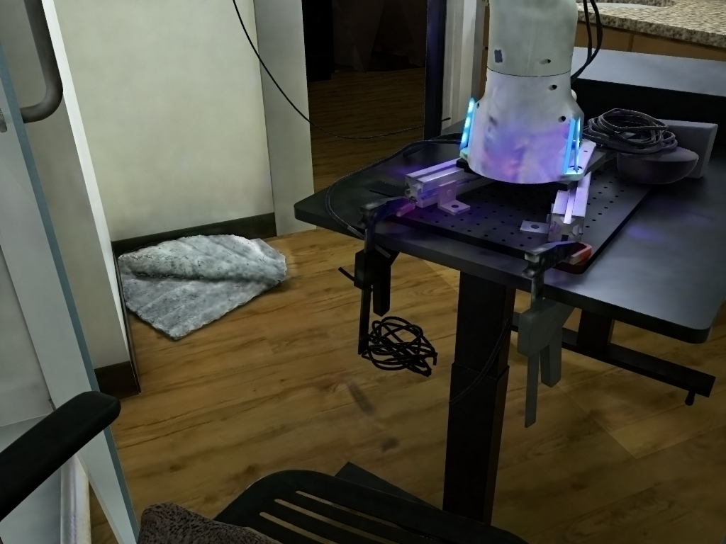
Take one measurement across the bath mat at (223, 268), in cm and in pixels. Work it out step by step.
True size ≈ 58.9 cm
Opposite edges: (125, 303), (278, 250)
Size in pixels = √((278 − 125)² + (303 − 250)²) = 162 px
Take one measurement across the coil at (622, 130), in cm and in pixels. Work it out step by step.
True size ≈ 13.7 cm
Opposite edges: (585, 126), (674, 137)
Size in pixels = √((674 − 585)² + (137 − 126)²) = 90 px
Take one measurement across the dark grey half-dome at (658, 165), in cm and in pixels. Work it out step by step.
True size ≈ 4.7 cm
Opposite edges: (657, 153), (660, 184)
Size in pixels = √((660 − 657)² + (184 − 153)²) = 31 px
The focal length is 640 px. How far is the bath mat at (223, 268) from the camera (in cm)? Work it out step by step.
Depth = focal length × true size ÷ size in pixels = 640 × 58.9 ÷ 162 = 232.7 cm
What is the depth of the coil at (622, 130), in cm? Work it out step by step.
Depth = focal length × true size ÷ size in pixels = 640 × 13.7 ÷ 90 = 97.4 cm
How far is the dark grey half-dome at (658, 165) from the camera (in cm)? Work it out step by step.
Depth = focal length × true size ÷ size in pixels = 640 × 4.7 ÷ 31 = 97.0 cm
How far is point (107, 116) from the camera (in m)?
2.176
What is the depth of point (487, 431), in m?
1.047
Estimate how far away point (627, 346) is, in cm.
190.4
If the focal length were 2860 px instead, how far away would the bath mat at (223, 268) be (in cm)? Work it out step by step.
Depth = focal length × true size ÷ size in pixels = 2860 × 58.9 ÷ 162 = 1039.8 cm
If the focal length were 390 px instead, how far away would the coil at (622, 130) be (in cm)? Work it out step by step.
Depth = focal length × true size ÷ size in pixels = 390 × 13.7 ÷ 90 = 59.4 cm
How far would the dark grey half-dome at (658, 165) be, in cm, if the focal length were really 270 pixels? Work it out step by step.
Depth = focal length × true size ÷ size in pixels = 270 × 4.7 ÷ 31 = 40.9 cm
